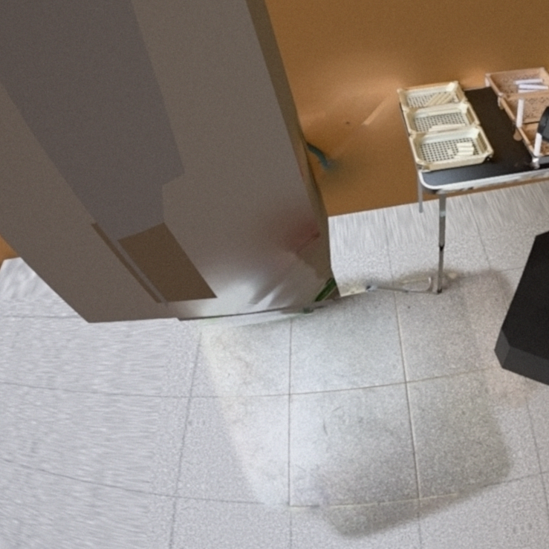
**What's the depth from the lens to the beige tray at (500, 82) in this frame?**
1.52 m

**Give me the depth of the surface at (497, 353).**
1.53 m

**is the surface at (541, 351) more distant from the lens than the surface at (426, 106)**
nope

